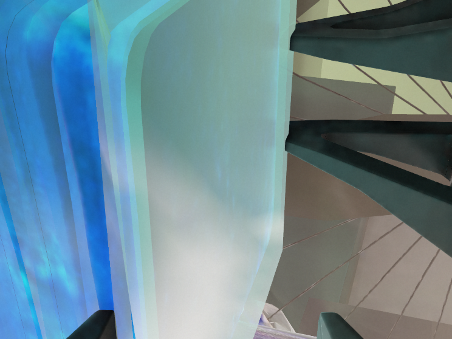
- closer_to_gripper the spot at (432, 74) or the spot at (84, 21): spot at (84, 21)
